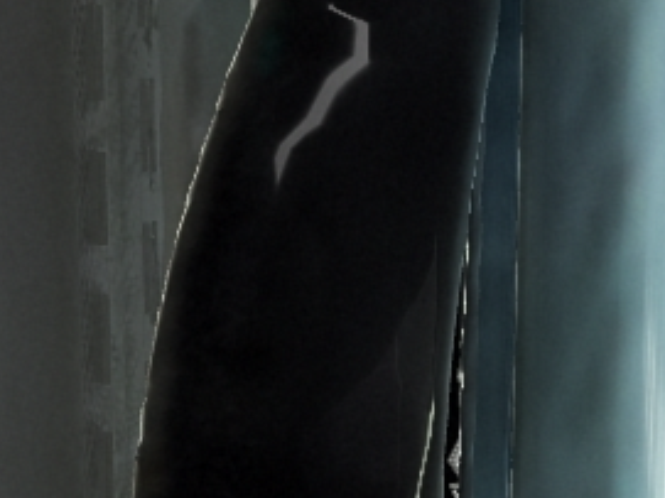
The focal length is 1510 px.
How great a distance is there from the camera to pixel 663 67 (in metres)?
0.118

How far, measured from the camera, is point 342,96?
0.345 ft

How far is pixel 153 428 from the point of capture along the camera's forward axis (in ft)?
0.325

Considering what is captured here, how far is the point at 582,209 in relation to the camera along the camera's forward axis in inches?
4.82

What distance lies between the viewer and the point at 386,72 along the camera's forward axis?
107 millimetres

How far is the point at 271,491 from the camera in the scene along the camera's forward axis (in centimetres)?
9.9

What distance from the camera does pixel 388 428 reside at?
0.102 meters

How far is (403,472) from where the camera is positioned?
10.2 cm

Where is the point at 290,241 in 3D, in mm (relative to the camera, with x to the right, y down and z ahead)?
(-3, 0, 101)

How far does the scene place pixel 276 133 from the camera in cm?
10.3

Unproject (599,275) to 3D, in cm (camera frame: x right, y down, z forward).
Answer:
(2.2, 0.2, 12.2)

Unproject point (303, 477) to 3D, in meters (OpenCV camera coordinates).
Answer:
(-0.002, 0.015, 0.099)
